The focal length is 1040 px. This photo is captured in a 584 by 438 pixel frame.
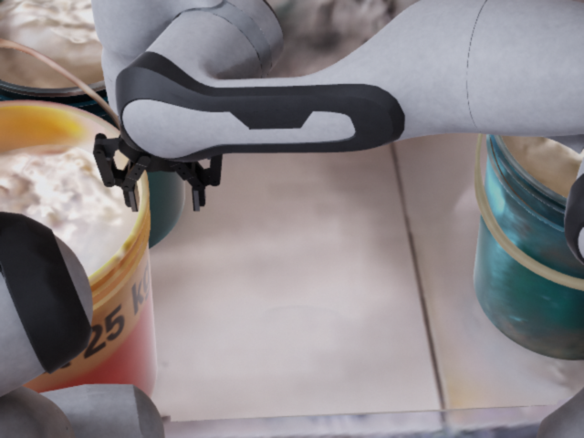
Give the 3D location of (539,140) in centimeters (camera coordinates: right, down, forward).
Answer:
(31.5, -9.9, 131.9)

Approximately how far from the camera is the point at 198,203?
3.788ft

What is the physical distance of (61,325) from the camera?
654mm

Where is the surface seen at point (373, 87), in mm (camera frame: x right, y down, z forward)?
(62, -100, 784)

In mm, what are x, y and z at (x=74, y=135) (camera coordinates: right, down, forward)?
(-266, -102, 1266)

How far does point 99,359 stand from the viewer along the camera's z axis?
47.32 inches

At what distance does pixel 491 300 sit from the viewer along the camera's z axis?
1.470 metres

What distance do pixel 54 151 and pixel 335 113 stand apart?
572mm

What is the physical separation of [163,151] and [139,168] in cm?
23.0

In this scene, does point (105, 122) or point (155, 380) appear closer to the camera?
point (105, 122)

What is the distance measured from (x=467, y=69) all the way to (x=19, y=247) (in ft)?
1.139

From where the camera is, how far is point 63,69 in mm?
1246

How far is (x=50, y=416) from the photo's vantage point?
2.444 ft

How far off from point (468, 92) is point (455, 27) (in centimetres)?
4.9

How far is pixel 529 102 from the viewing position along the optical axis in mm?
755

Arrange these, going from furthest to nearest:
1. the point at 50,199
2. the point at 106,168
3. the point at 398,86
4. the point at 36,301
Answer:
the point at 50,199
the point at 106,168
the point at 398,86
the point at 36,301

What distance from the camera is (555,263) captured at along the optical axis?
129.8 centimetres

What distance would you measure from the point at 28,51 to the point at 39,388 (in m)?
0.401

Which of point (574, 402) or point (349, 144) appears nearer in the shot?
point (349, 144)

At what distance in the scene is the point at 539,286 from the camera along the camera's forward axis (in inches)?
53.15

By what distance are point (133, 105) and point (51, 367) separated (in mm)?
267

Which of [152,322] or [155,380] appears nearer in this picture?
[152,322]

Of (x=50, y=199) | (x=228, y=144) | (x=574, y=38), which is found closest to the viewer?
(x=574, y=38)
